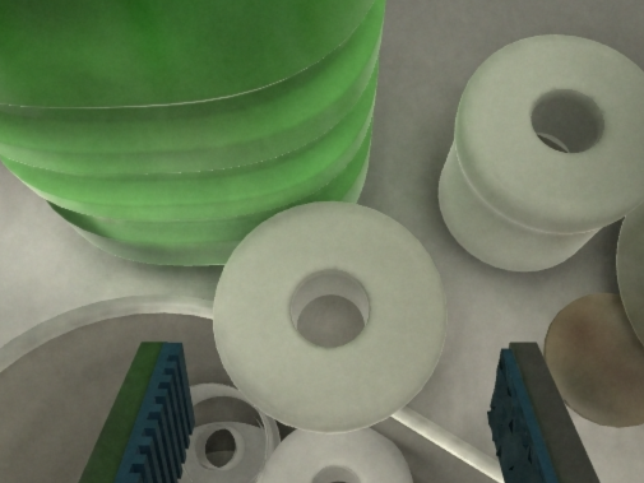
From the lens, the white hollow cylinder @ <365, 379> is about 148 mm away.
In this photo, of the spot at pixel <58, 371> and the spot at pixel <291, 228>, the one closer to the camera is the spot at pixel <291, 228>.
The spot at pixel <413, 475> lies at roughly 296 mm from the camera.
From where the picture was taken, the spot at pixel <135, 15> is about 91 mm away.
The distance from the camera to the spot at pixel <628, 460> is 190 mm.
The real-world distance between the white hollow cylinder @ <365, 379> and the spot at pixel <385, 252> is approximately 31 mm.
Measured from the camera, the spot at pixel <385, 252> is 158 mm away.
